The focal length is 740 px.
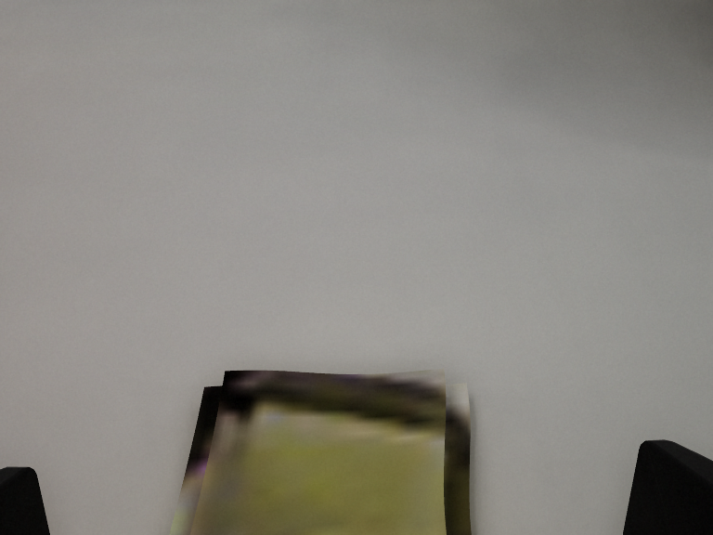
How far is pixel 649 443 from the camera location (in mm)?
72

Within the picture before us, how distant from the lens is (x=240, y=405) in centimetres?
11.2

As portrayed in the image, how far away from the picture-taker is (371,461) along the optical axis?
0.105 meters

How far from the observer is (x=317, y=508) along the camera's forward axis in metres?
0.099

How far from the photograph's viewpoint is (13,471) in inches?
2.83

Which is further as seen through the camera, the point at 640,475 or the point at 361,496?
the point at 361,496

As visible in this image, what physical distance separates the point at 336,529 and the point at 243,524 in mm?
12

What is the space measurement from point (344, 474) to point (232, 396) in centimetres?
2.2

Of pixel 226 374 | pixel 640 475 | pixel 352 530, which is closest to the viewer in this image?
pixel 640 475

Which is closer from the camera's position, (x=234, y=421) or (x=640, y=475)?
(x=640, y=475)

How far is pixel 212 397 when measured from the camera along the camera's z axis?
0.121 metres

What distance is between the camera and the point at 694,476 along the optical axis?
6.2 cm

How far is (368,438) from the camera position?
10.8 cm

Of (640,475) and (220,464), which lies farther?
(220,464)

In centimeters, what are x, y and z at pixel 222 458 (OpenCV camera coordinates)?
(-1.9, 2.7, 10.5)

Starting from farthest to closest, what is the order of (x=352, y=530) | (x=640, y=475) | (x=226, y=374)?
(x=226, y=374)
(x=352, y=530)
(x=640, y=475)

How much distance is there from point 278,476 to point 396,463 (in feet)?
0.055

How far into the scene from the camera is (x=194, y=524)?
97 mm

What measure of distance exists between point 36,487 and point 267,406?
0.137 feet

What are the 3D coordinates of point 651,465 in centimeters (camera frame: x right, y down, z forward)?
(2.8, 1.9, 7.1)

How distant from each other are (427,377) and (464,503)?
0.79 inches

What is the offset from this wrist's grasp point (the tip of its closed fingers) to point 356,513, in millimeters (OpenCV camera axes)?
(2, 8, 21)

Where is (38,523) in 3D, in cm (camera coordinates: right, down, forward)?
(-3.2, 2.6, 7.5)

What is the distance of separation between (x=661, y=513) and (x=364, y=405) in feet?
0.170

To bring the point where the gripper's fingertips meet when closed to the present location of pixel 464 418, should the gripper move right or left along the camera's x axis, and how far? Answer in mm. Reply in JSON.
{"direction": "right", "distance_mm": 19}

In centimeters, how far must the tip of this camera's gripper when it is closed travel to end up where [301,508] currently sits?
2.3
